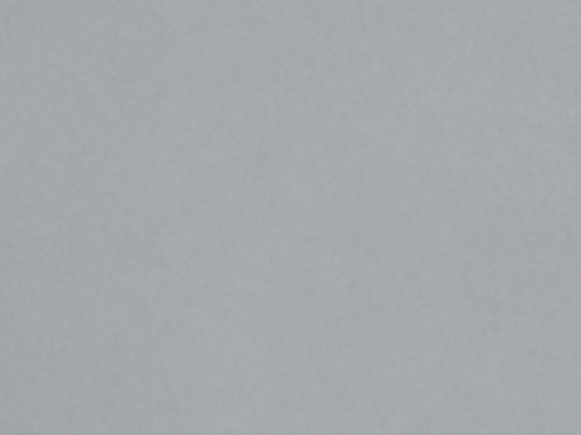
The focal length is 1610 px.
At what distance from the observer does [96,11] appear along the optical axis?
31.2 centimetres

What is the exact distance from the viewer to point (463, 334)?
246 mm

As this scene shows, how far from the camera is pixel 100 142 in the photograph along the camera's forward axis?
287 millimetres

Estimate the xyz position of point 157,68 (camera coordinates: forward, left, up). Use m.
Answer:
(0.298, 0.024, 0.027)

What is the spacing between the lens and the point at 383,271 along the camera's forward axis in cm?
25.7

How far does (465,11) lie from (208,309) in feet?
0.263

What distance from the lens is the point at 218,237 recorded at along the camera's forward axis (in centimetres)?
26.7

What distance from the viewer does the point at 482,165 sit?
0.269 m

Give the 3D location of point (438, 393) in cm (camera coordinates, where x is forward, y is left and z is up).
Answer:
(23.9, -2.2, -2.6)

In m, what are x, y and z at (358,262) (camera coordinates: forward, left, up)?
(0.259, -0.011, -0.007)

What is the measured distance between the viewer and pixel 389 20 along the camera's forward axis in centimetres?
29.8

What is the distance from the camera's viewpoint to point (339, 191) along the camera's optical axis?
27.0 cm

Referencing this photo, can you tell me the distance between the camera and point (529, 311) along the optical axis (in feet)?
0.810

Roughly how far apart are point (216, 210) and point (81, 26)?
5.9cm
